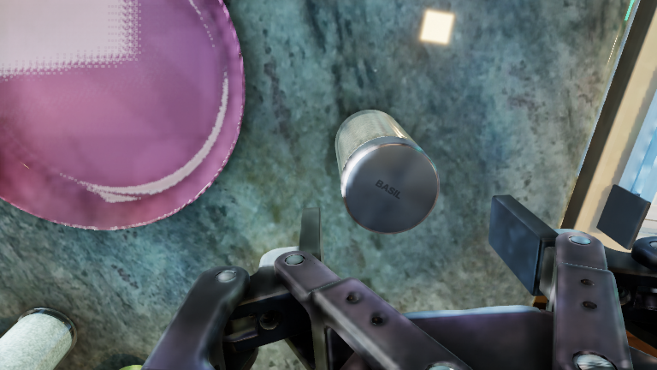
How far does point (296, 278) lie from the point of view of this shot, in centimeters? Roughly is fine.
around 11 cm

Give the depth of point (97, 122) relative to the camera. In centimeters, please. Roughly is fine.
around 26 cm

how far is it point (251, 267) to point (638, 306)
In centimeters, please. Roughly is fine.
around 24 cm

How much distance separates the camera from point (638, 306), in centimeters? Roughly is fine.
around 11 cm

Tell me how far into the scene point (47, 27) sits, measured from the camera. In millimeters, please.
around 244 mm

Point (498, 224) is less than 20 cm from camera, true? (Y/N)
Y

